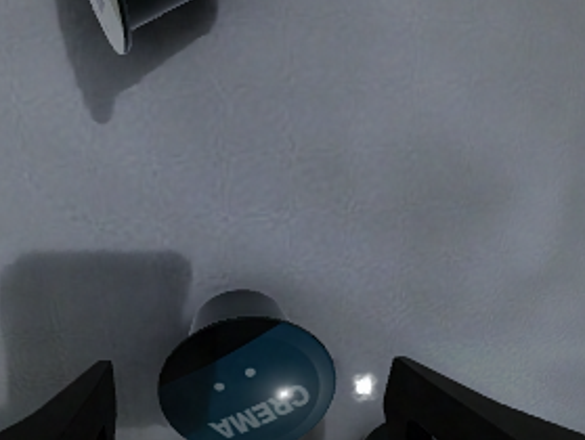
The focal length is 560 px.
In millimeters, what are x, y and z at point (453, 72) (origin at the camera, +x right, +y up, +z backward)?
(38, 34, -122)

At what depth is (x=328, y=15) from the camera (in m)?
0.11

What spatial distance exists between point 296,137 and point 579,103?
7.5 centimetres

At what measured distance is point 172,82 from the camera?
0.11 m

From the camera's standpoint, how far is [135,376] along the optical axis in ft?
0.46

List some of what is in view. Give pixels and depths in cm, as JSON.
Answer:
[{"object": "blue capsule", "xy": [252, 359], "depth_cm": 11.1}]

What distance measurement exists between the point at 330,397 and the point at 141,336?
2.00 inches

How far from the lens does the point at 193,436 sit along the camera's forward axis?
118 mm

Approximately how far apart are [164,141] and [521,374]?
128mm

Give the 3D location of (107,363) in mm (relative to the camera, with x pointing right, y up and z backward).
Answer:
(-37, -29, -105)

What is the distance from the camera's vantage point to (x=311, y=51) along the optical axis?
11.6cm

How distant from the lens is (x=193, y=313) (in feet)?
0.45

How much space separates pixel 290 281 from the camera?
0.448 ft

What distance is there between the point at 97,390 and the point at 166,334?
4.6 cm

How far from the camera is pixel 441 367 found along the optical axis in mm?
156
